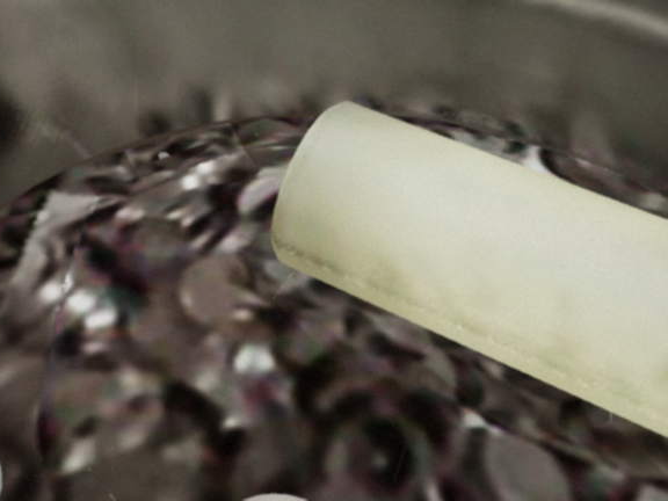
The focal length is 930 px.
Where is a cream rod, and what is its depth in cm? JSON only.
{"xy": [605, 320], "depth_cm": 14.7}
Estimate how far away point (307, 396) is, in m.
0.17
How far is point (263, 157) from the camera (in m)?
0.22
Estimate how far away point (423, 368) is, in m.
0.17
